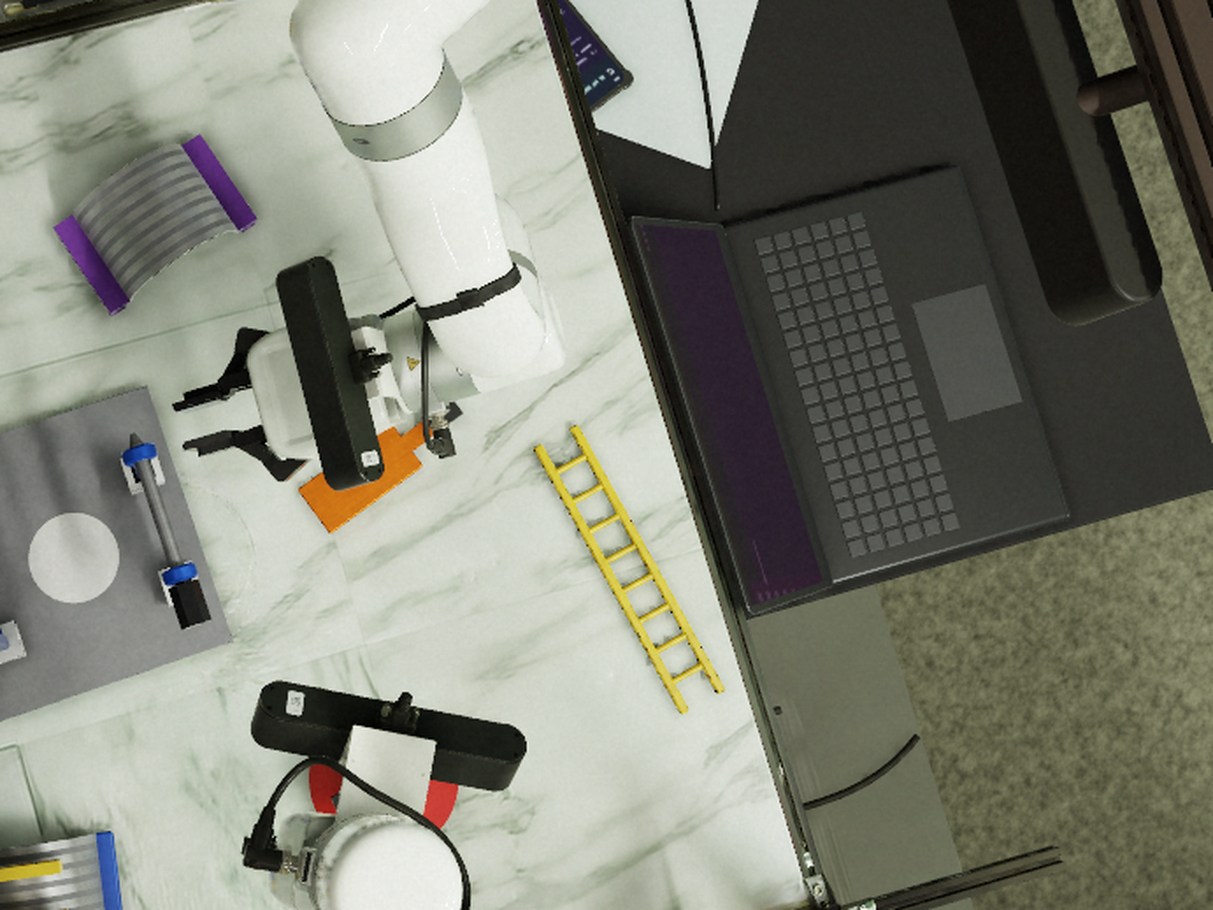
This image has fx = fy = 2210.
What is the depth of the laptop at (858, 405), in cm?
212.8
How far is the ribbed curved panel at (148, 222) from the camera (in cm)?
191.8
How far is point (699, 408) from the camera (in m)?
1.95
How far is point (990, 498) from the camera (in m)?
2.12
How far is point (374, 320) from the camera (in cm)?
172.7
